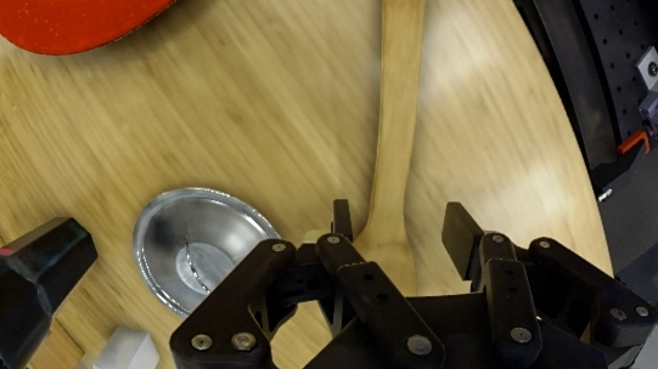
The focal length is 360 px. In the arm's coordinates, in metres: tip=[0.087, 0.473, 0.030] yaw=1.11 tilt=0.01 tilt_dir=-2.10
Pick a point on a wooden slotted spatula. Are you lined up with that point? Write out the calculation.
Wooden slotted spatula: pixel (384, 214)
Going straight down, the gripper lands at: (385, 186)
Error right in the picture ≈ 0.001 m
Error up in the picture ≈ -0.018 m
Picture right, in the arm's axes = (cos(yaw), sin(yaw)) = (cos(1.11), sin(1.11)) = (0.445, 0.896)
Picture up, in the arm's axes = (-sin(yaw), cos(yaw)) = (-0.896, 0.445)
Move = error right × picture right + error up × picture up = 0.001 × (0.445, 0.896) + (-0.018) × (-0.896, 0.445) = (0.017, -0.007) m
Target = tip + move = (0.087, 0.473) + (0.017, -0.007) = (0.104, 0.466) m
Distance to move = √(0.017² + (-0.007)²) = 0.018 m
Lined up (within 0.02 m)? 0.018 < 0.02, so yes
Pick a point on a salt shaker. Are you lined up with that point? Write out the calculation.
Salt shaker: pixel (113, 367)
Going straight down, the gripper lands at: (385, 186)
Error right in the picture ≈ -0.200 m
Error up in the picture ≈ -0.152 m
Picture right, in the arm's axes = (cos(yaw), sin(yaw)) = (cos(1.11), sin(1.11)) = (0.445, 0.896)
Picture up, in the arm's axes = (-sin(yaw), cos(yaw)) = (-0.896, 0.445)
Move = error right × picture right + error up × picture up = -0.200 × (0.445, 0.896) + (-0.152) × (-0.896, 0.445) = (0.047, -0.247) m
Target = tip + move = (0.087, 0.473) + (0.047, -0.247) = (0.134, 0.226) m
Distance to move = √(0.047² + (-0.247)²) = 0.251 m
Lined up (within 0.02 m)? 0.251 ≥ 0.02, so no
